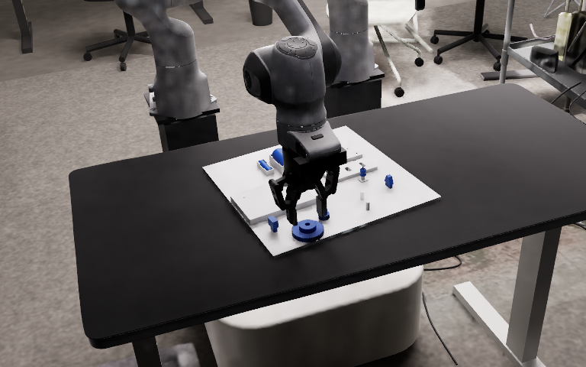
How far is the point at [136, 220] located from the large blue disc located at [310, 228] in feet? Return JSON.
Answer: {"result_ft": 1.2}
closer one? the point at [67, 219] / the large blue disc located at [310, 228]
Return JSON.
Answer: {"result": "large blue disc located at [310, 228]"}
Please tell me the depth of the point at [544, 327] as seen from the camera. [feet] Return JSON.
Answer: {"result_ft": 6.8}
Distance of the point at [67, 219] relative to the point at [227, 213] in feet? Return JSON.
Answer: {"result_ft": 5.4}
